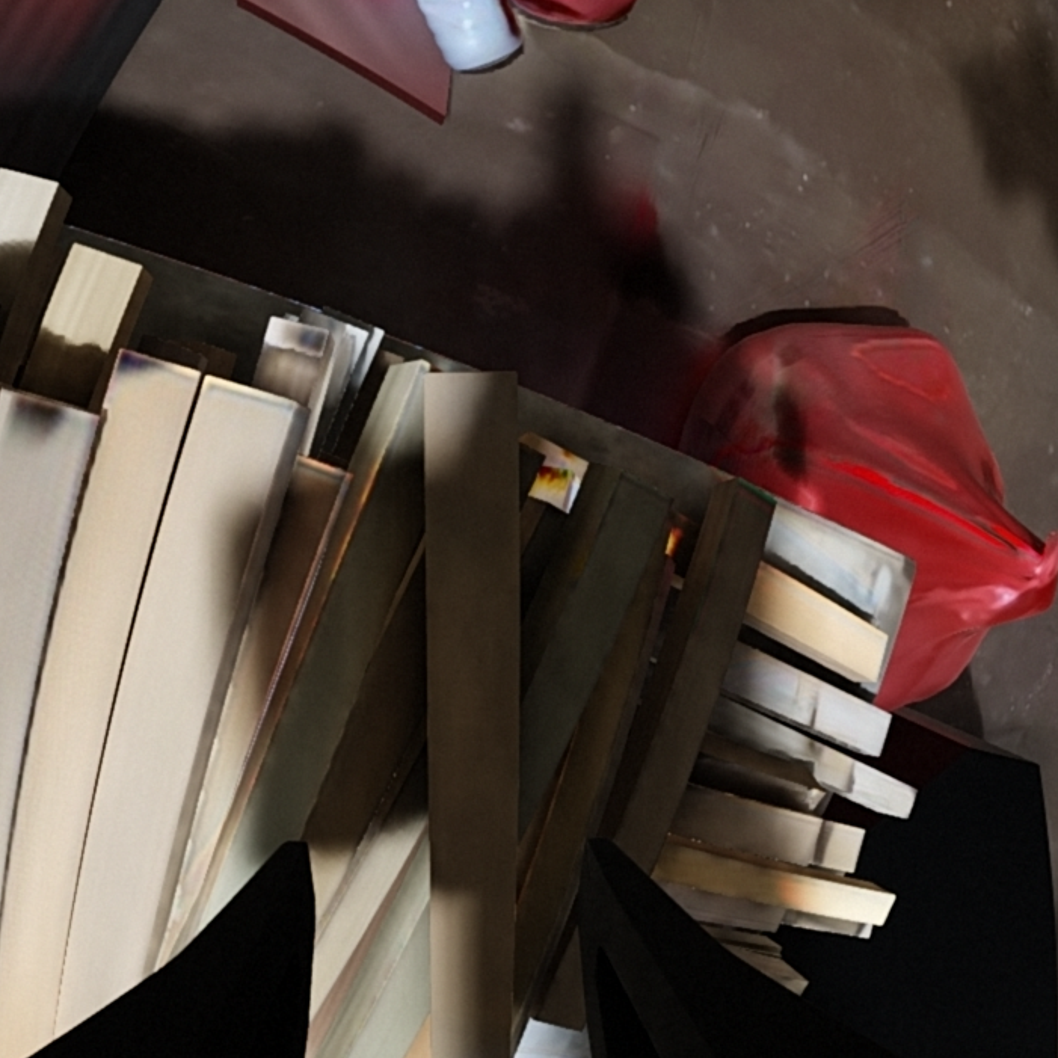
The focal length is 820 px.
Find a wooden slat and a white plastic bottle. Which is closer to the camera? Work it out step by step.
Wooden slat: at (467, 734), depth ≈ 14.1 cm
White plastic bottle: at (476, 35), depth ≈ 51.5 cm
Depths: 14.1 < 51.5
Closer: wooden slat
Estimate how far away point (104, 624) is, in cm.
13.1
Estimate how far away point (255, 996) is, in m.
0.070
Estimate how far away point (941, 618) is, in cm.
39.7
